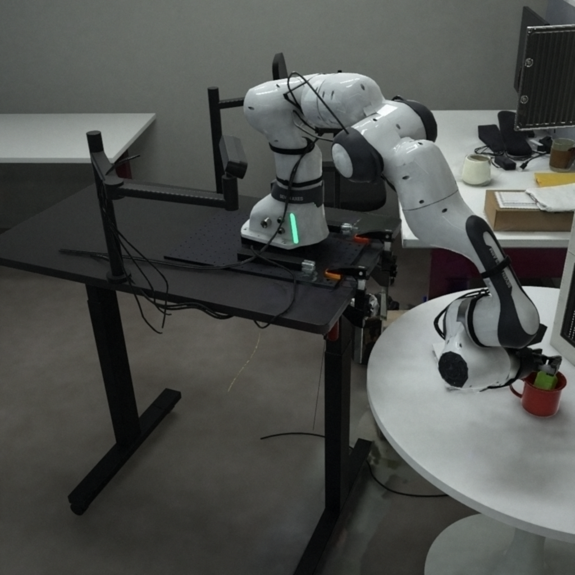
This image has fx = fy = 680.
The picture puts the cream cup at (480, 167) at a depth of 2.62 m.
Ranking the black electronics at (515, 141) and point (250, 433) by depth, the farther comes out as the black electronics at (515, 141).
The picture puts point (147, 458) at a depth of 2.48 m.
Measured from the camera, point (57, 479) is 2.40 m away.
